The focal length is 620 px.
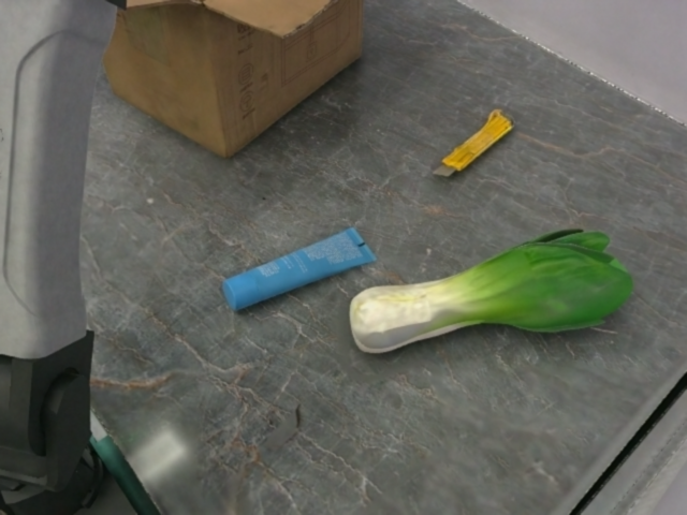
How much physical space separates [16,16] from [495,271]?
37.5 cm

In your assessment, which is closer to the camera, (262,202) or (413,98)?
(262,202)

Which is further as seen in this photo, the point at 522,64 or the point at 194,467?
the point at 522,64

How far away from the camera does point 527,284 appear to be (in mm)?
501

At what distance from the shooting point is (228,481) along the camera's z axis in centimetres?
46.0

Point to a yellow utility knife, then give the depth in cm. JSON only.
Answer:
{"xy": [477, 142], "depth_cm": 68.9}

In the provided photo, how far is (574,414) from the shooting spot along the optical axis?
503 millimetres

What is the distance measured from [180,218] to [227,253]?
68 millimetres

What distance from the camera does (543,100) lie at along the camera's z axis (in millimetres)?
766

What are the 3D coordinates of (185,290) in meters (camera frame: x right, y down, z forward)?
(-0.145, 0.030, 0.567)

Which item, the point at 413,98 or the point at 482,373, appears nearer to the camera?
the point at 482,373

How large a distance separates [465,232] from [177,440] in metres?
0.334

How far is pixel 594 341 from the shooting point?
54.8cm

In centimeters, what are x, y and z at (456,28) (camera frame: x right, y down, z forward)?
(15.8, -31.9, 86.2)

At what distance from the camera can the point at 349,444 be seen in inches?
18.93

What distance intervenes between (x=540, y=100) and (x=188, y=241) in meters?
0.463

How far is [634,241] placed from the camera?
62.4cm

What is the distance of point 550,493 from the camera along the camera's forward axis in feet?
1.519
